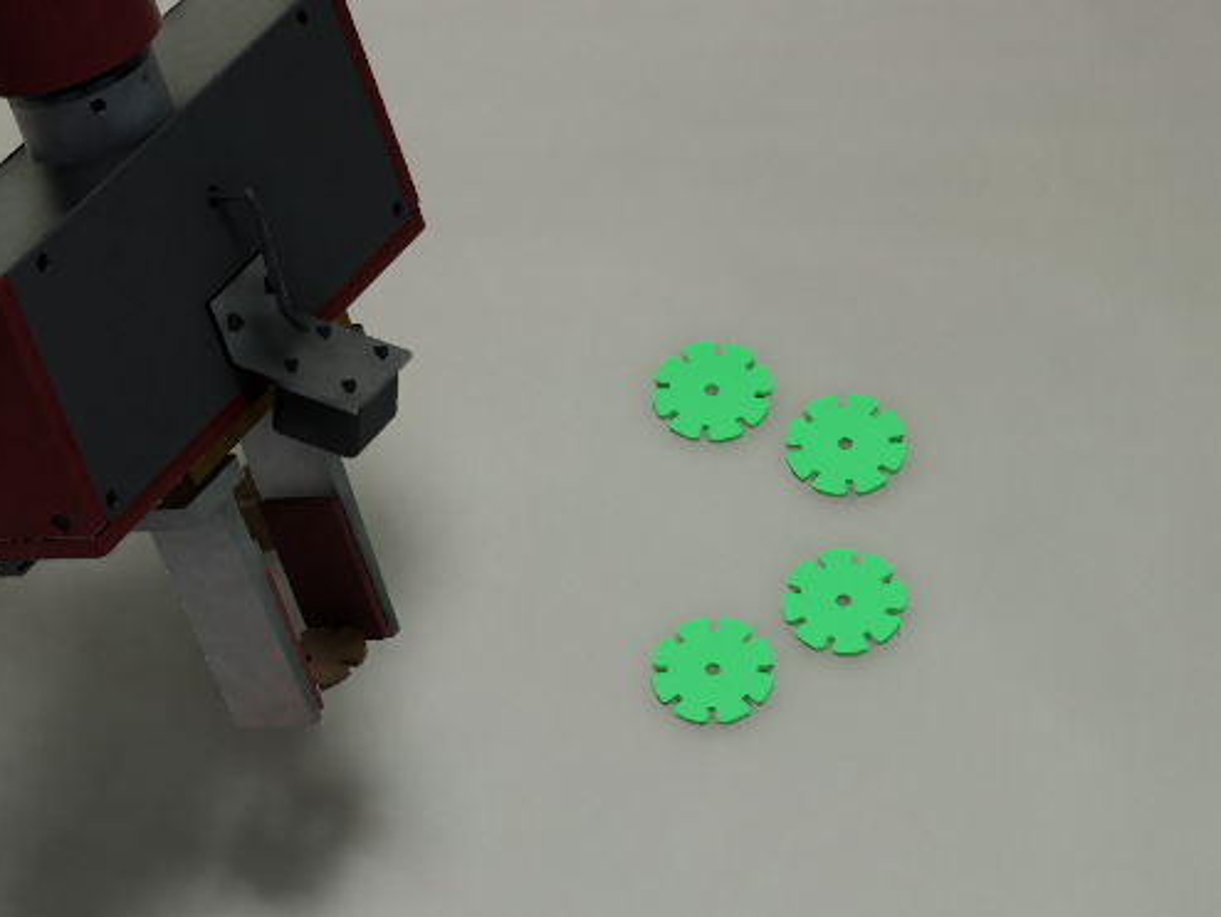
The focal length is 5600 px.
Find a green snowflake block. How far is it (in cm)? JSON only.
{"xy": [866, 460], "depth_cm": 152.9}
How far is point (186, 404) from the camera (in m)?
1.34
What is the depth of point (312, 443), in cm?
135.8
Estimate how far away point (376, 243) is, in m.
1.41
